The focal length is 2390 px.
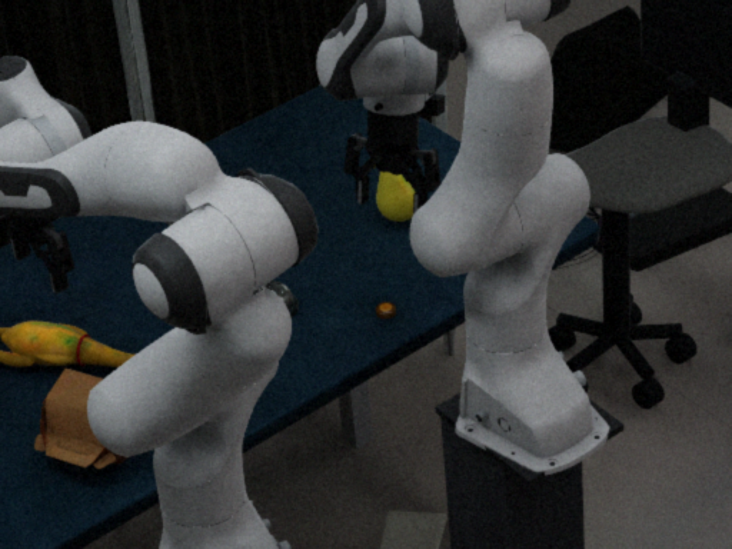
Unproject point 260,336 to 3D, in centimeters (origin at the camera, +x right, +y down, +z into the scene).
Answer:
(-11.7, 6.9, 265.3)

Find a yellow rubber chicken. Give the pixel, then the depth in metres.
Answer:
(40, 340), 3.461 metres

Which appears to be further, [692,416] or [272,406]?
[692,416]

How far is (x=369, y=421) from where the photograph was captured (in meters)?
4.36

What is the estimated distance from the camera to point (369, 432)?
14.362 ft

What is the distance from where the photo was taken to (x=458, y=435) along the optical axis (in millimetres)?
3308

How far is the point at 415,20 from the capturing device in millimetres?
2922

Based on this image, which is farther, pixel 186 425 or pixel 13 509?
pixel 13 509

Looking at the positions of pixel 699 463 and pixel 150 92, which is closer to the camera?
pixel 150 92

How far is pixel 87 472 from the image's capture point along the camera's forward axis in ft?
10.86

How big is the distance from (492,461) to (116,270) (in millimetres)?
711

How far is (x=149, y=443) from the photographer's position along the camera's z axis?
286.3 cm

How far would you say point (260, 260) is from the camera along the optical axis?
261.2cm

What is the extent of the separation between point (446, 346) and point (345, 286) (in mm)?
979

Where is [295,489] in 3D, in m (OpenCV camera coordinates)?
(-0.127, 0.387, 4.303)

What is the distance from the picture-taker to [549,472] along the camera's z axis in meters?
3.23

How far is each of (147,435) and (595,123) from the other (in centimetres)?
235.0

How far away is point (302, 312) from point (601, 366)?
1.10 meters
